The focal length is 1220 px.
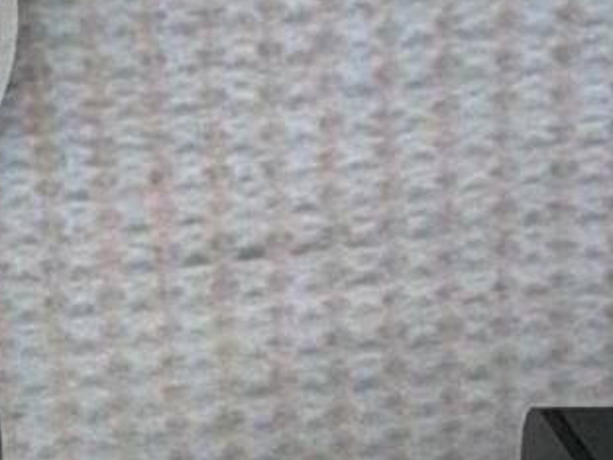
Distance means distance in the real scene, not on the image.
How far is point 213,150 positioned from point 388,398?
0.064m

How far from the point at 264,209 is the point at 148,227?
23 millimetres

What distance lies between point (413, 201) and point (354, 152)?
1.6 centimetres

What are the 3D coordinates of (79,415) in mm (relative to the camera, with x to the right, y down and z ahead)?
(-47, 38, 252)

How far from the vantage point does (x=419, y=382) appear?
0.837ft

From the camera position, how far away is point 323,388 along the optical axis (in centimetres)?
25.4

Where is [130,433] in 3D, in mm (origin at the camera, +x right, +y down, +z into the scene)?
(-37, 42, 254)

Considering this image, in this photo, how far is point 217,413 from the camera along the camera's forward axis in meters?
0.254

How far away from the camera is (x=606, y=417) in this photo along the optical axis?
0.100 meters

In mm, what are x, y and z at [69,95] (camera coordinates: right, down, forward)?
(-46, -26, 232)

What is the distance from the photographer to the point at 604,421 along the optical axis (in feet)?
0.325

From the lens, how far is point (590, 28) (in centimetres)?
23.5

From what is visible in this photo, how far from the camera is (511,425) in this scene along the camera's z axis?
259 mm

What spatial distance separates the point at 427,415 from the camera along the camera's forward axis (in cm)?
25.7

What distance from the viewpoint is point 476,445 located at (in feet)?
0.854

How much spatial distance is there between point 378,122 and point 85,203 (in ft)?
0.195
